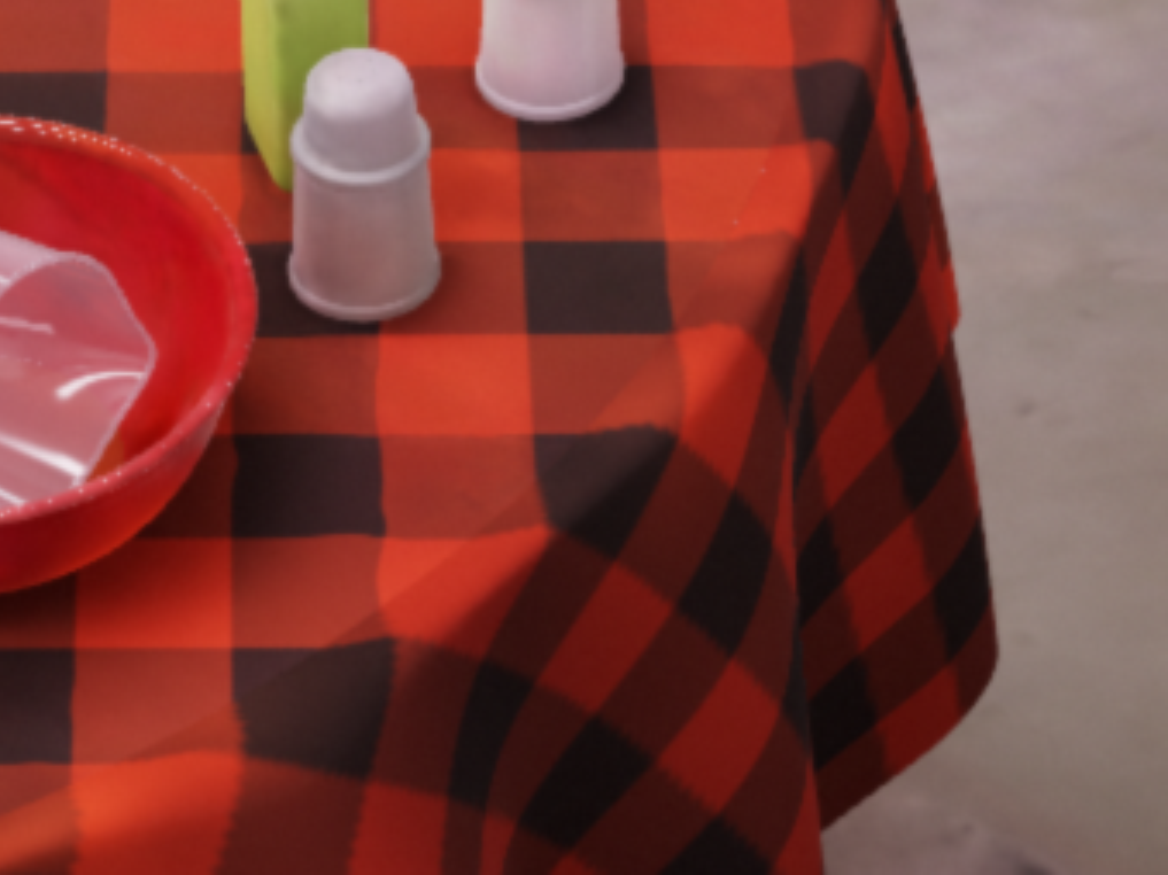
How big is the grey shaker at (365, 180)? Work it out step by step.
Physical size: about 7.8 cm
Edges: (365, 48), (365, 320)
Size in the image = 320 - 48 = 272 px
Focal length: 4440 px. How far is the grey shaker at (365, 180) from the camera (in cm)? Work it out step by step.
Depth = focal length * physical size / size in the image = 4440 * 7.8 / 272 = 127.3 cm
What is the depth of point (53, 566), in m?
1.13
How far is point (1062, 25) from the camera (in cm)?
249.8
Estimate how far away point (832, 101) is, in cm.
128.4
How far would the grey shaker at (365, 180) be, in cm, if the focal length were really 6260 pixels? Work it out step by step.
Depth = focal length * physical size / size in the image = 6260 * 7.8 / 272 = 179.5 cm
